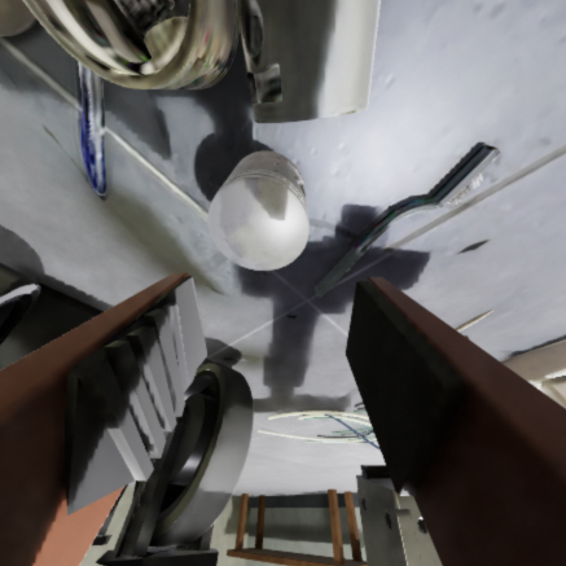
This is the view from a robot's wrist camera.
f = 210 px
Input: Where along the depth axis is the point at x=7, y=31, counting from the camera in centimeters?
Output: 11.7 centimetres.
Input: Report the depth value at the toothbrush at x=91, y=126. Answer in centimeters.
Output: The toothbrush at x=91, y=126 sits about 13.5 centimetres away.
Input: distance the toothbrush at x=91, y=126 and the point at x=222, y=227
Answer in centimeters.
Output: The distance is about 10.7 centimetres.
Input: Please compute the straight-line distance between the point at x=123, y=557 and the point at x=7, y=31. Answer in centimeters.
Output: Just about 37.7 centimetres.
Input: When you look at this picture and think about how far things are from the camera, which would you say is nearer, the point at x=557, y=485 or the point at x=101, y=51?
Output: That's the point at x=557, y=485.
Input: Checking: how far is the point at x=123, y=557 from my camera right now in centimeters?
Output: I'd say 18.3 centimetres.
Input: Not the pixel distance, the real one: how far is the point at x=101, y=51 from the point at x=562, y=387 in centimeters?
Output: Somewhere around 52.3 centimetres.
